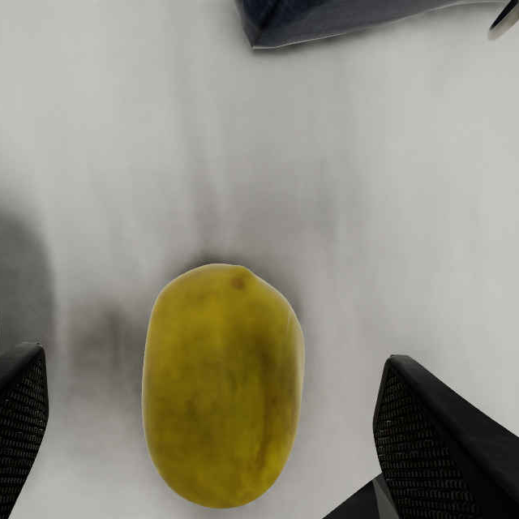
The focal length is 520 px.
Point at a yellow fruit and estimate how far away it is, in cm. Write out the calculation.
Position in the image: (233, 329)
Opposite edges: (210, 507), (233, 265)
Size in the image = sqrt((233 - 210)^2 + (507 - 265)^2) = 243 px
Actual size: about 6.6 cm
Distance = focal length * actual size / size in the image = 520 * 6.6 / 243 = 14.1 cm
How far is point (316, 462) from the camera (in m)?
0.18
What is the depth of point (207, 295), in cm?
13.5
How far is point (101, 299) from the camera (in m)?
0.17
